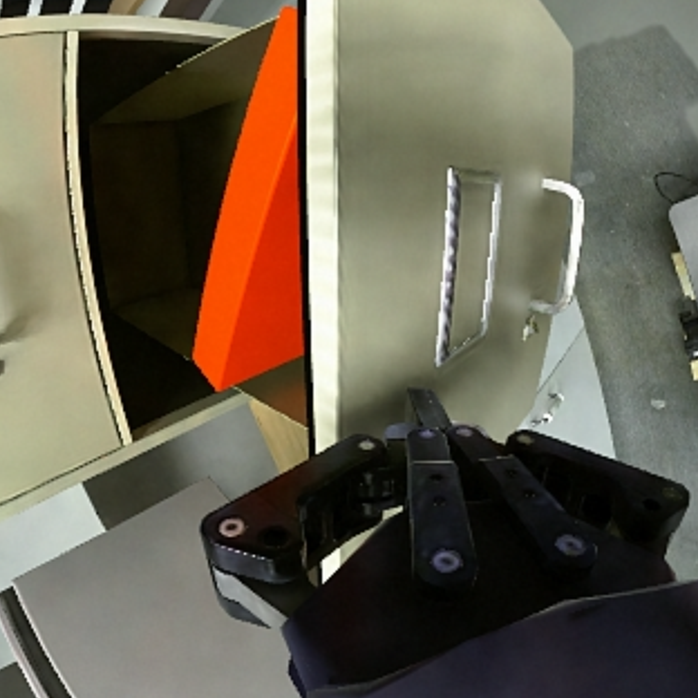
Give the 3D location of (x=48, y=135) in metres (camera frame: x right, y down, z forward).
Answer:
(-0.210, -0.153, 0.214)

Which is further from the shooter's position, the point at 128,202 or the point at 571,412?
the point at 571,412

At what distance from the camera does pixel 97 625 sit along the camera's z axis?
0.920 ft

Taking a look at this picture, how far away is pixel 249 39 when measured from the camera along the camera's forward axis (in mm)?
270

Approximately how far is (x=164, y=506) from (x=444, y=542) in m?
0.428

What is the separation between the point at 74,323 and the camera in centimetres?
27.3

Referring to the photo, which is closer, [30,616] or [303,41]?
[303,41]

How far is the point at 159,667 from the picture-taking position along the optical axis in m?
0.270

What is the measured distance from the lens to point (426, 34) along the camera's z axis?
11.4 cm

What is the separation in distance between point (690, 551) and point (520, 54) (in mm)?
1805

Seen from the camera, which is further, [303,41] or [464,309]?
[464,309]

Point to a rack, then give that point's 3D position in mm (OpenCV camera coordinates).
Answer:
(39, 1), at (-632, -731, 474)

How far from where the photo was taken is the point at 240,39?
26.8 cm

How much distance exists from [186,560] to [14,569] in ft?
2.085

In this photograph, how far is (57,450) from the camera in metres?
0.280

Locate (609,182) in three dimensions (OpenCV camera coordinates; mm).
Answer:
(797, -514, 1037)

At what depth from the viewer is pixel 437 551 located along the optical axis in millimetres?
68

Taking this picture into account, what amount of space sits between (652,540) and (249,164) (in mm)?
262
